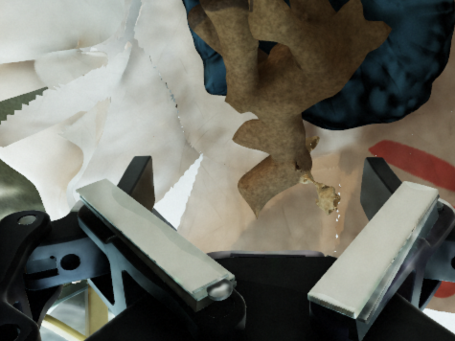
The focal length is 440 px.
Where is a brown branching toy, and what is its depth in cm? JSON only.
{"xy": [307, 55], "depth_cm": 27.9}
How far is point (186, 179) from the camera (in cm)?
50.4
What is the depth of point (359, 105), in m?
0.347
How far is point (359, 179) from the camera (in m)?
0.390
